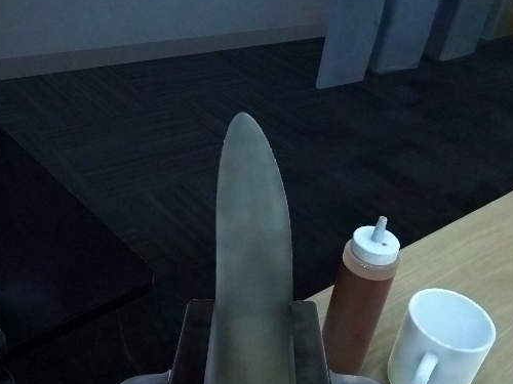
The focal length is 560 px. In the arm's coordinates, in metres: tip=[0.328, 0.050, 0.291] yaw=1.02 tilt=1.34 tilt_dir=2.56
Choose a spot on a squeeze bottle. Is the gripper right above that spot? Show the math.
Squeeze bottle: pixel (362, 296)
Spot straight below the gripper: below the image
Offset right in the image ≈ 0.118 m
Offset up in the image ≈ 0.258 m
Image right, in the arm's axes = (cos(yaw), sin(yaw)) = (cos(1.02), sin(1.02)) = (0.523, 0.852)
Image up, in the arm's axes = (-sin(yaw), cos(yaw)) = (-0.852, 0.523)
Move = offset right · image right + offset up · image up = 0.118 · (0.523, 0.852) + 0.258 · (-0.852, 0.523) = (-0.158, 0.235) m
Goal = tip + move = (0.328, 0.050) + (-0.158, 0.235) = (0.170, 0.285) m
Distance to move = √((-0.158)² + 0.235²) = 0.283 m
Lined up (within 0.02 m)? 0.283 ≥ 0.02, so no
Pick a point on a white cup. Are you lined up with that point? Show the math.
White cup: pixel (455, 352)
Spot straight below the gripper: below the image
Offset right in the image ≈ 0.198 m
Offset up in the image ≈ 0.225 m
Image right, in the arm's axes = (cos(yaw), sin(yaw)) = (cos(1.02), sin(1.02)) = (0.523, 0.852)
Image up, in the arm's axes = (-sin(yaw), cos(yaw)) = (-0.852, 0.523)
Move = offset right · image right + offset up · image up = 0.198 · (0.523, 0.852) + 0.225 · (-0.852, 0.523) = (-0.088, 0.286) m
Goal = tip + move = (0.328, 0.050) + (-0.088, 0.286) = (0.240, 0.336) m
Distance to move = √((-0.088)² + 0.286²) = 0.299 m
Lined up (within 0.02 m)? 0.299 ≥ 0.02, so no
